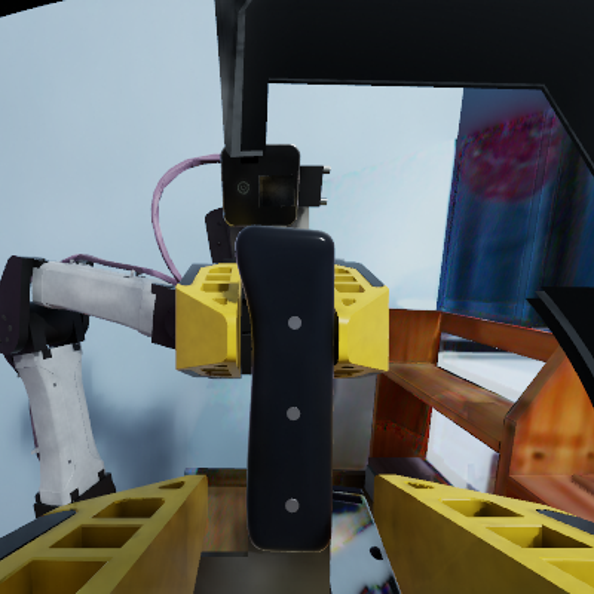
### Would moving the gripper 70 cm in its pointing direction leave it still before the spot at pixel column 80, row 403?
(1) No
(2) Yes
1

### How far is the spot at pixel column 80, row 403 laterally from where the fingertips are?
(1) 25 cm right
(2) 25 cm left
2

### what is distance of the spot at pixel column 325, row 303 to the camera
(1) 9 cm
(2) 5 cm
(3) 3 cm
1

### How far does the TCP still need to travel forward to reach the level of the spot at pixel column 91, row 447?
(1) 29 cm
(2) 64 cm
(3) 6 cm
(4) 13 cm
1

### The distance from the gripper fingertips to the black handled knife @ column 297, row 271 is what?
(1) 13 cm
(2) 7 cm
2

### up/down in my cam frame to face the spot at pixel column 325, row 303
(1) down
(2) up
2

